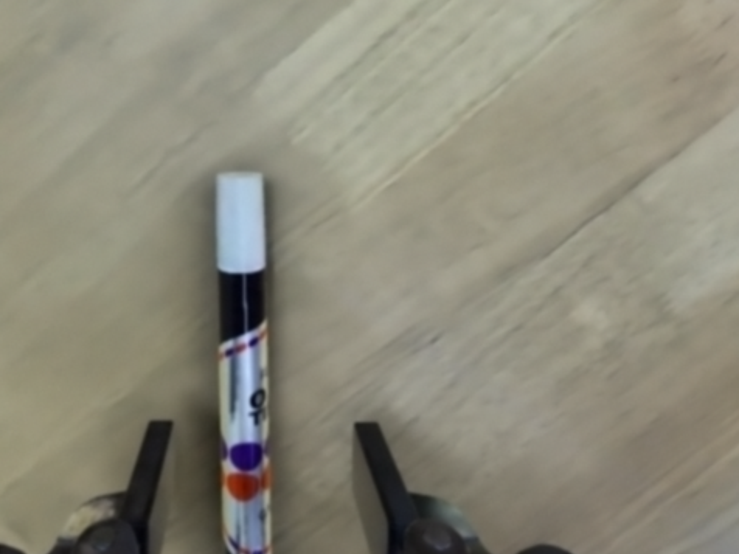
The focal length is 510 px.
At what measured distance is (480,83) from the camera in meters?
0.16

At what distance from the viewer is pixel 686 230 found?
19.6 cm

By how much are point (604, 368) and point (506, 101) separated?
0.315 feet

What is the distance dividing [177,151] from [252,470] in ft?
0.32

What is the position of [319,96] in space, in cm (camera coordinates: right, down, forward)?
(-1.7, -5.6, 14.8)

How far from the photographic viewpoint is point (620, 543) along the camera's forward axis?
0.23 meters

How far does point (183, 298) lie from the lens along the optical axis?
158 mm

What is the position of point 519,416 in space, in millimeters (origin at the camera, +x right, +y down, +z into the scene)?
(43, 41, 204)

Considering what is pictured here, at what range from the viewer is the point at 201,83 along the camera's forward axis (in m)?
0.14

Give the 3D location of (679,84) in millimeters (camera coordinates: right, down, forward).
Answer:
(91, -64, 178)

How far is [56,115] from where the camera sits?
0.13 meters

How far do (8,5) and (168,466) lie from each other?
0.14m

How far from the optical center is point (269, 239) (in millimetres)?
159

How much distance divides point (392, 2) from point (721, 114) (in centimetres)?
11.0

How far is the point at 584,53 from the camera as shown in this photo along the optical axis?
0.547ft

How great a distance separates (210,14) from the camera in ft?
0.43
